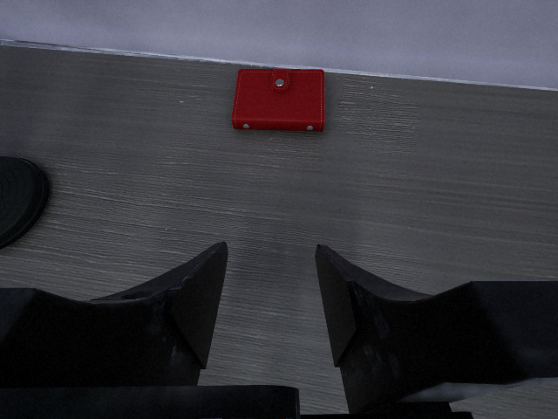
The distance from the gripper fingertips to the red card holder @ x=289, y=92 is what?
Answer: 8.3 in
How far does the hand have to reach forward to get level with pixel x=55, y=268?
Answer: 1.7 in
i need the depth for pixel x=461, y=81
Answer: 13.3 in
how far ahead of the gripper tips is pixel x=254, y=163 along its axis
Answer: 5.6 in
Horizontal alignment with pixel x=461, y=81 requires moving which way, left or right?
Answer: right
